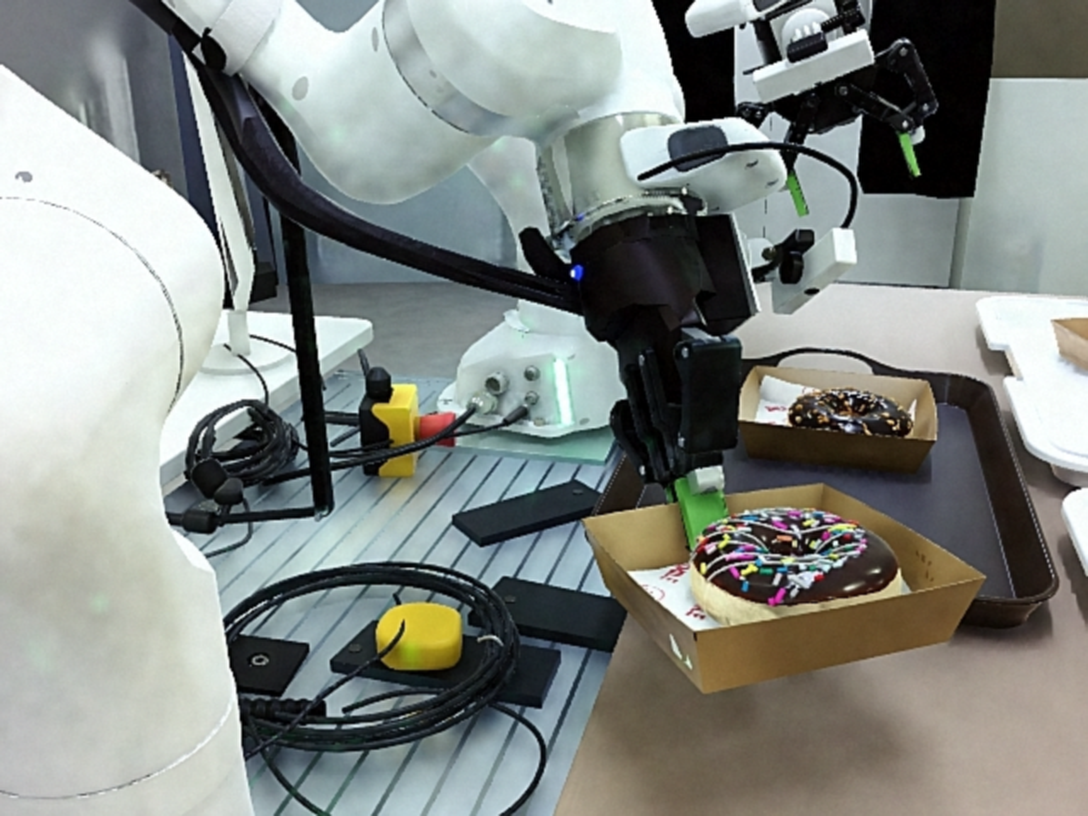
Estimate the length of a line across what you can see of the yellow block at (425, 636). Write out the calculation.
Actual size ≈ 6.3 cm
Endpoints: (376, 636), (461, 636)
Apparent size = 461 - 376 = 85 px
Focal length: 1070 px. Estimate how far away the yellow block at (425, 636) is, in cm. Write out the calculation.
Distance from the camera = focal length × actual size / apparent size = 1070 × 6.3 / 85 = 79.3 cm
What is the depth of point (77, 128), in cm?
42.5
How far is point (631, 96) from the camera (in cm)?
57.7
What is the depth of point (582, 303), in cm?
58.7
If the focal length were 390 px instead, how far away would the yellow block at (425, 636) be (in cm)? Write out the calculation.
Distance from the camera = focal length × actual size / apparent size = 390 × 6.3 / 85 = 28.9 cm
